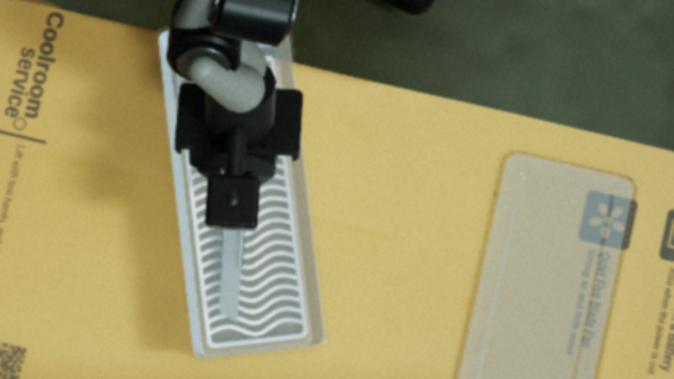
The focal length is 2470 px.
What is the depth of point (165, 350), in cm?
210.6
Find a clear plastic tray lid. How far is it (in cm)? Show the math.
Pixel: (541, 252)
Edge pixels: (469, 311), (605, 341)
Size in the image = √((605 - 469)² + (341 - 311)²) = 139 px
Actual size ≈ 11.9 cm
Depth = focal length · actual size / size in the image = 2470 · 11.9 / 139 = 211.5 cm
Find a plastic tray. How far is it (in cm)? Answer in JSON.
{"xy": [313, 267], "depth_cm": 206.5}
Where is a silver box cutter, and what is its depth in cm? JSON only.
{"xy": [234, 268], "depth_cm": 208.9}
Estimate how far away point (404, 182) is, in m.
2.13
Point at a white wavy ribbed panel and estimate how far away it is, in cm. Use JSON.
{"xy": [205, 306], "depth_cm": 210.3}
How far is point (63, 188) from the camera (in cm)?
212.2
